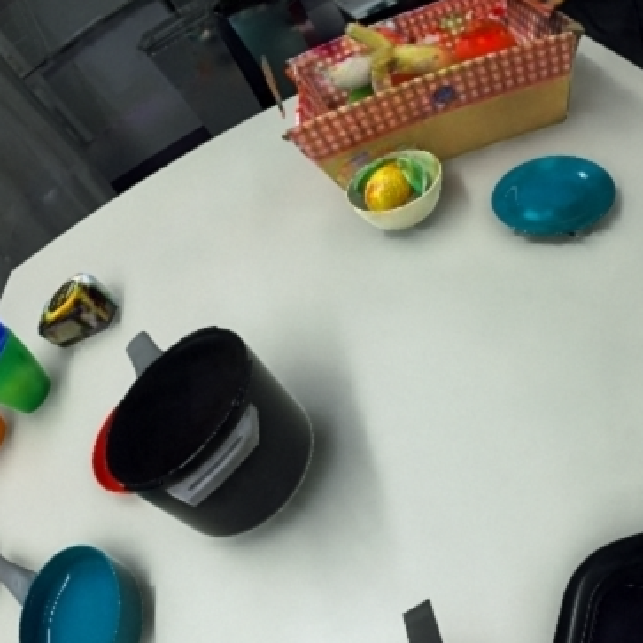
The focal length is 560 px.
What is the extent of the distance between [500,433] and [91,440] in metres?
0.36

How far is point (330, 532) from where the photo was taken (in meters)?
0.32

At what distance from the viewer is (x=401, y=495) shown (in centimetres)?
31.1

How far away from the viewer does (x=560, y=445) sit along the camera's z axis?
0.29 meters

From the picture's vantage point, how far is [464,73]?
41.3cm

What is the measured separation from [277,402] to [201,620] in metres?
0.15

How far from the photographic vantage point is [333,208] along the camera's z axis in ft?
1.73

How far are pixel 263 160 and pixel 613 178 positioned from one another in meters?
0.40

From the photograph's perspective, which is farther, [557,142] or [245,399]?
[557,142]

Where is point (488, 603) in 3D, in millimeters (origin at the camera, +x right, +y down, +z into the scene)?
(86, 141, 249)

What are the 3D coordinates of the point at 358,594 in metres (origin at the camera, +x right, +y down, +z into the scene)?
(0.021, 0.150, 0.282)

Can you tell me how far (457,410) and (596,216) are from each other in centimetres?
17.8

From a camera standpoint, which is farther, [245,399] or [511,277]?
[511,277]

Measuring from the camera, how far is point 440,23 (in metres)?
0.54

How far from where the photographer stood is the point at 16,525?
447 millimetres

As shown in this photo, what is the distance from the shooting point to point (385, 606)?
0.888ft

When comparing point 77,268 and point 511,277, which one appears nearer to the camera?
point 511,277

